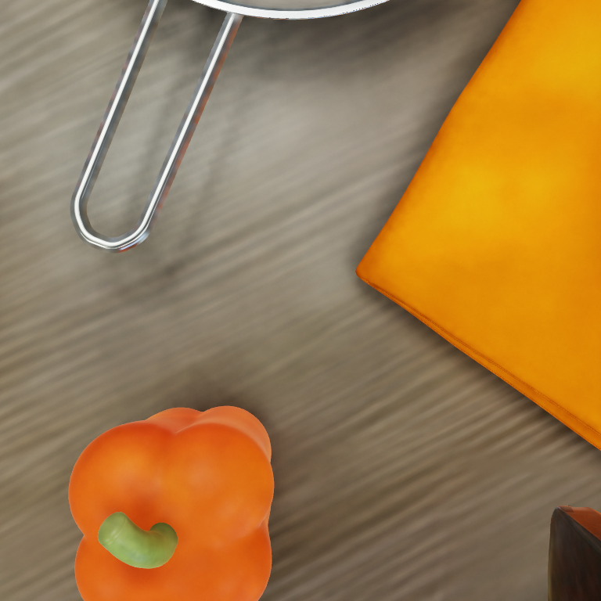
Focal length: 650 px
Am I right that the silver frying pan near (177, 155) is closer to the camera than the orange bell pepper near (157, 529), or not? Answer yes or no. no
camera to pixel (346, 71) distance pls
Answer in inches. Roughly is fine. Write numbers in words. eight inches
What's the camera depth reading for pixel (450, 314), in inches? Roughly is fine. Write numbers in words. seven inches
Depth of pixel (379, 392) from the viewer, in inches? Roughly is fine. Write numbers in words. eight inches
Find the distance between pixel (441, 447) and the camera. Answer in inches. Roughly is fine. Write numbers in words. eight inches
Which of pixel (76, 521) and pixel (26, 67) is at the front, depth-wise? pixel (76, 521)
